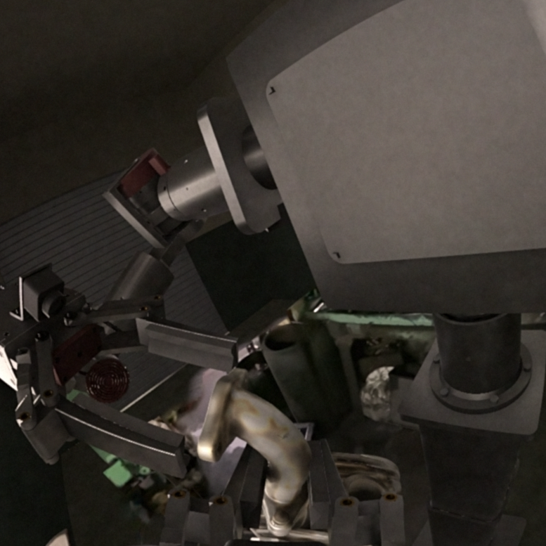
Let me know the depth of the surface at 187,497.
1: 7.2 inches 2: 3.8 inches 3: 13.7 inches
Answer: 2: 3.8 inches
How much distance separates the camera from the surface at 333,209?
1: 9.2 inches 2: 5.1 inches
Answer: 1: 9.2 inches
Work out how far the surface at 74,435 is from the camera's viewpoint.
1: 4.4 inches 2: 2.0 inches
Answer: 1: 4.4 inches
